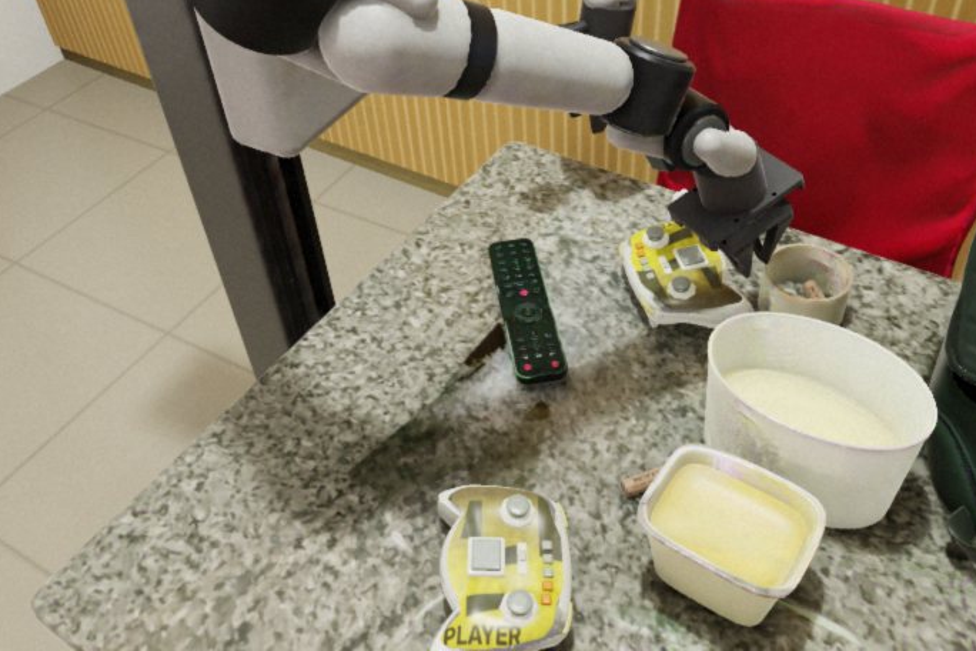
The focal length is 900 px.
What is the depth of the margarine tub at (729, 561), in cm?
60.2
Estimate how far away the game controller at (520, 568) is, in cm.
66.6
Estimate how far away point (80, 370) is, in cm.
187.4
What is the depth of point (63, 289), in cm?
206.8
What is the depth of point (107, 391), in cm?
182.5
